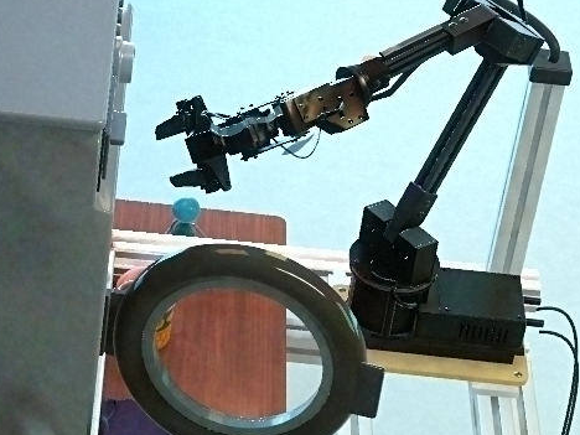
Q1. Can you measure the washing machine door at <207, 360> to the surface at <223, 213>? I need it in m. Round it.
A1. 0.6 m

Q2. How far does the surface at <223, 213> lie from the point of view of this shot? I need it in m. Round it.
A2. 2.8 m

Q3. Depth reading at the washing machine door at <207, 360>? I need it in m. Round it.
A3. 2.3 m

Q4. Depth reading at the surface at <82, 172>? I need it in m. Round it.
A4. 2.1 m

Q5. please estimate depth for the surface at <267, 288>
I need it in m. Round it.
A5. 2.2 m

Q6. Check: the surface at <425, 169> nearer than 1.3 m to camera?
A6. no

